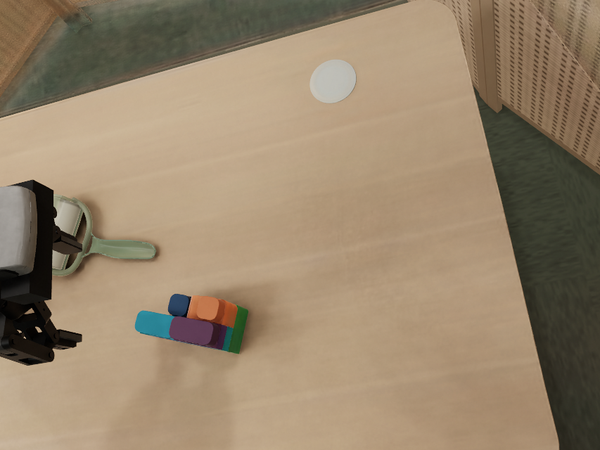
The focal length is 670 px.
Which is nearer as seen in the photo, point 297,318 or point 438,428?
point 438,428

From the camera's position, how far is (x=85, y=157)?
109.3cm

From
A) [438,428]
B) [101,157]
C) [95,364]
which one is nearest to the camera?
[438,428]

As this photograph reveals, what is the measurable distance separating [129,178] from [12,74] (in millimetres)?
1302

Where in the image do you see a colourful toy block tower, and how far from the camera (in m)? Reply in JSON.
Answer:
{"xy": [198, 325], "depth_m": 0.847}

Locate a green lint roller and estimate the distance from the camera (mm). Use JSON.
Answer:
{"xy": [67, 216], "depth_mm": 1024}

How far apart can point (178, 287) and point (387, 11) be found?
51.5 centimetres

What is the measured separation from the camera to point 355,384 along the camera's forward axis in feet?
2.84

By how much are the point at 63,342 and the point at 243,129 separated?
48.9 cm

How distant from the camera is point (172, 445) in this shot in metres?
0.92

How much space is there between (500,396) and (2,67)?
1.85 metres

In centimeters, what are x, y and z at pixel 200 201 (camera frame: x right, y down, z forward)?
(-15.0, -3.5, 100.8)

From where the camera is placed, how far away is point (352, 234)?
0.92 meters

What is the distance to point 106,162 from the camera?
3.536ft

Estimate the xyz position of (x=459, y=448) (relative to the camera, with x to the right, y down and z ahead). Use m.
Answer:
(0.193, 0.270, 0.810)

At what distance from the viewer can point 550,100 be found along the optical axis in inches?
54.24

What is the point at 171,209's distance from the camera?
1.02 metres

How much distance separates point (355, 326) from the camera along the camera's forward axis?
2.910 feet

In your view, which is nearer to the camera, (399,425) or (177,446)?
(399,425)
